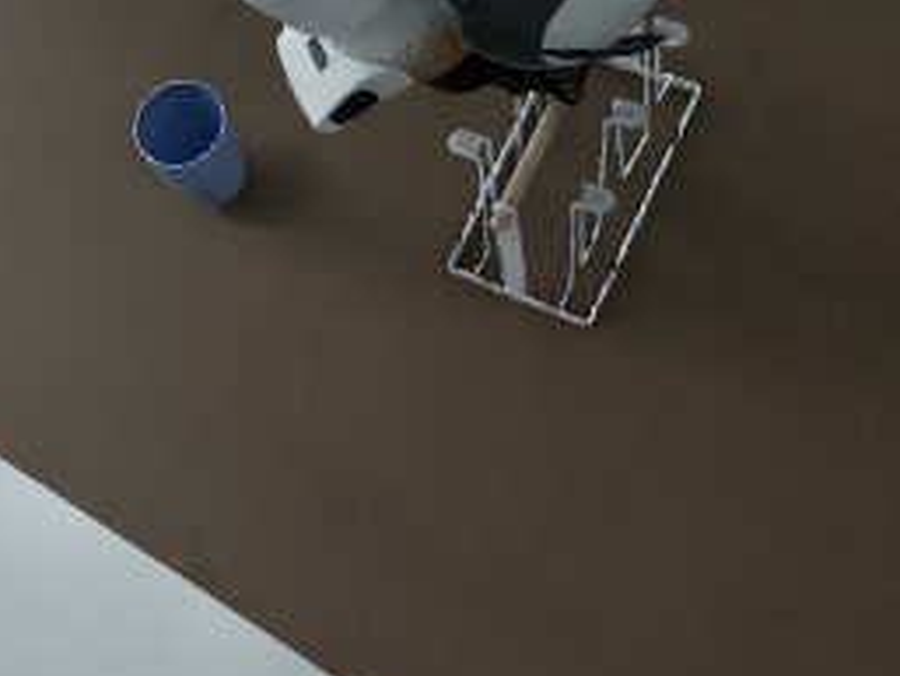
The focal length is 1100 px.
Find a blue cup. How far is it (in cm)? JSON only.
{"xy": [208, 169], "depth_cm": 91.1}
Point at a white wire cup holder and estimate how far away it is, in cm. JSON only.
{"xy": [534, 152], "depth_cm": 76.1}
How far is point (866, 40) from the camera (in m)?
0.92
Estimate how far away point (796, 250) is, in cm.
89.2
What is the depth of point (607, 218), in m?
0.93
